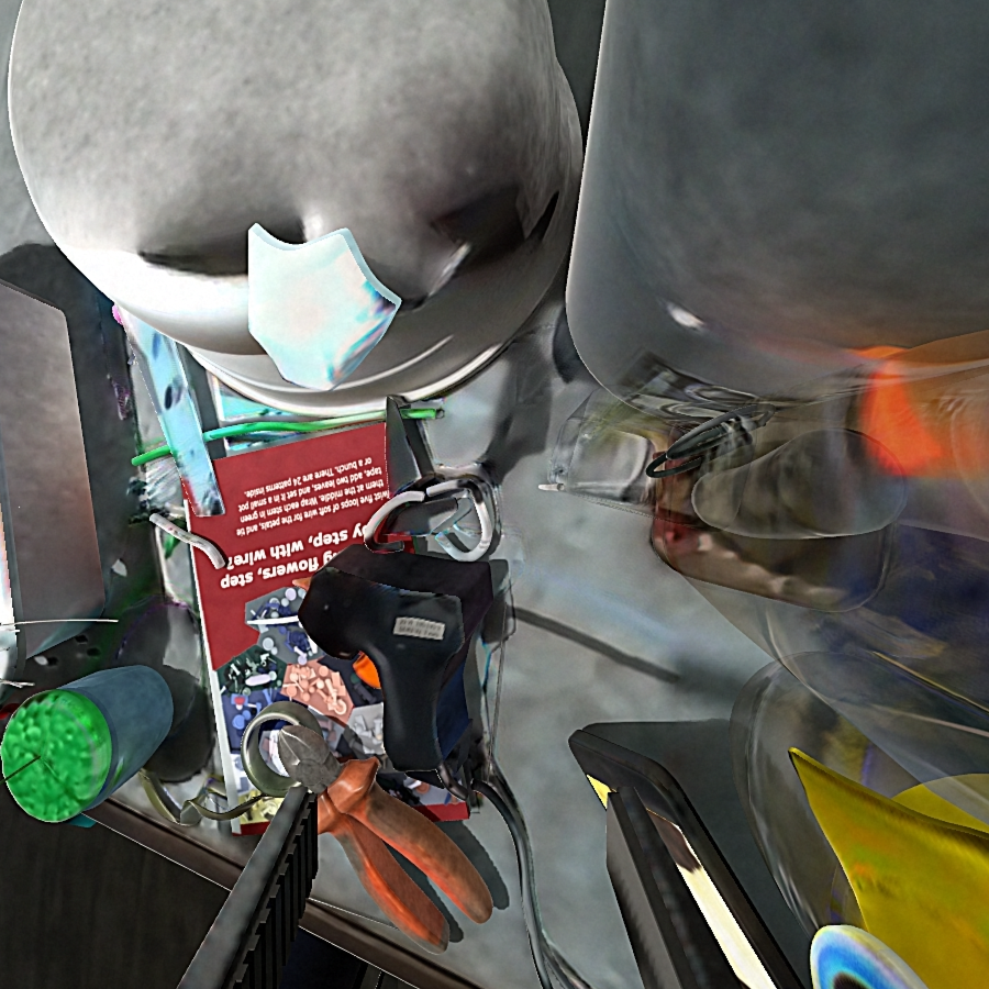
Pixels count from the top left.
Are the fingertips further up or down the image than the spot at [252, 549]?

Down

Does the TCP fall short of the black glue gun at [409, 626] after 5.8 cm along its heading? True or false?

True

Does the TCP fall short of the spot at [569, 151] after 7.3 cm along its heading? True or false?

True

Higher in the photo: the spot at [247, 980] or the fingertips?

The fingertips

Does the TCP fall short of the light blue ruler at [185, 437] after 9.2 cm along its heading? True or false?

True

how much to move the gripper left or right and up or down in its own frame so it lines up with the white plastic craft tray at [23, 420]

30.2 cm to the left; 10.6 cm up

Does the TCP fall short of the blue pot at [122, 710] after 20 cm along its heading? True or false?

False

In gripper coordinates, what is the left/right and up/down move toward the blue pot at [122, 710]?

21.1 cm to the left; 7.3 cm down

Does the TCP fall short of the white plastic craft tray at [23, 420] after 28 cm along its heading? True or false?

False

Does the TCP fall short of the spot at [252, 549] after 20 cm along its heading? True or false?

False

